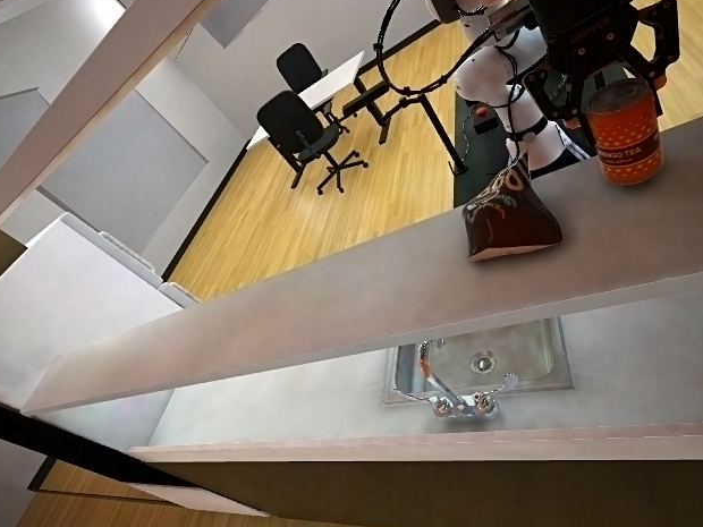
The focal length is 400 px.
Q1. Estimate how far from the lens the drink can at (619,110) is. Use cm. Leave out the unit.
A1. 39.2

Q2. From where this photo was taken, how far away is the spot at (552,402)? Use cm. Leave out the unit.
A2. 84.8

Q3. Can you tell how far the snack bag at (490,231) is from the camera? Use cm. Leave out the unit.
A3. 49.7

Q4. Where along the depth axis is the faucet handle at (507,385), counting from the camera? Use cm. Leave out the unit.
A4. 84.7

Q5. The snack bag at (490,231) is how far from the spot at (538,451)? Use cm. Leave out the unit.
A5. 51.4

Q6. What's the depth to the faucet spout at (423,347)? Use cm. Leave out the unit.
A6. 82.8

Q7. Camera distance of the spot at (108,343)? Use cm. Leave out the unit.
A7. 118.6

